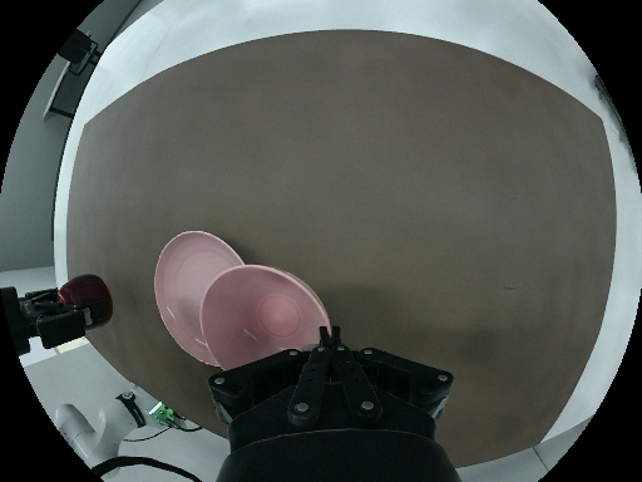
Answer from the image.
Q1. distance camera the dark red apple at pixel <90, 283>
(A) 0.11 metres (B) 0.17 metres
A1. (B)

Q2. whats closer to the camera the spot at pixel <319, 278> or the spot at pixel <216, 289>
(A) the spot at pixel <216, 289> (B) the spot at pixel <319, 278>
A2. (A)

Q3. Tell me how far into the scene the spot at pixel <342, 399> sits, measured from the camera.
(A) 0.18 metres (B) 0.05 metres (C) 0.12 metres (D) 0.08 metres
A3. (D)

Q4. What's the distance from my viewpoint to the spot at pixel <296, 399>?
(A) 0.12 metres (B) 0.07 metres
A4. (B)

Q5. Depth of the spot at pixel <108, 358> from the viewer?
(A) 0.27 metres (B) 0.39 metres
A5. (B)

